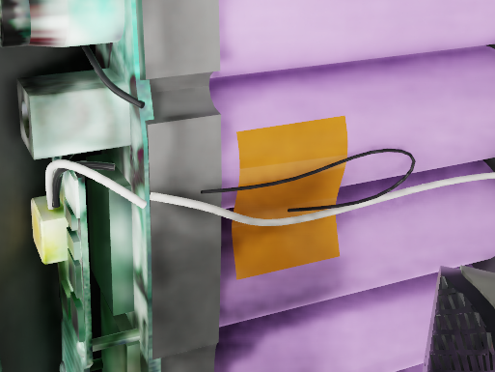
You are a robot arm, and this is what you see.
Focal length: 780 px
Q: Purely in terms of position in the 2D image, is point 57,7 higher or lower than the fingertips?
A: Higher
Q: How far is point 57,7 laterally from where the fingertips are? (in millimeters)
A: Left: 21 millimeters
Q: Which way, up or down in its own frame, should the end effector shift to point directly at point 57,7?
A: Up
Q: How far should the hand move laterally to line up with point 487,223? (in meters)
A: Right: 0.050 meters
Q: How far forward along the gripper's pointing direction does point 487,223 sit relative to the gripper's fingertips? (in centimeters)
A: 2.5 centimeters
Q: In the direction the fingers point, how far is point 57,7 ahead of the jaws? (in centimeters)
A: 0.6 centimeters
